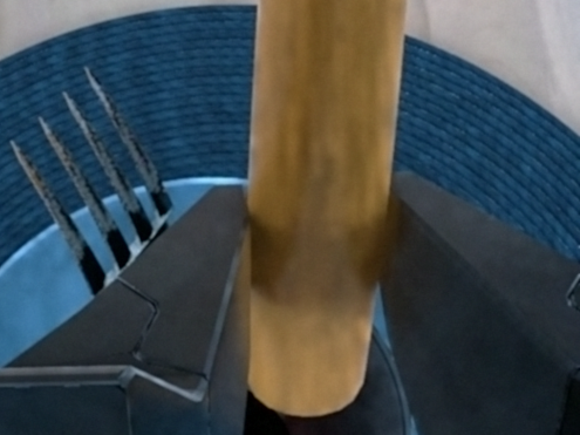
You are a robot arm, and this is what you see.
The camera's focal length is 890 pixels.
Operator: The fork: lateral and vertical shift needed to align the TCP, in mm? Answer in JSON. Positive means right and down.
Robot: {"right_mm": -36, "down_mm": 30}
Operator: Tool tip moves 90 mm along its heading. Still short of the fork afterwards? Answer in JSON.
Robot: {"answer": false}
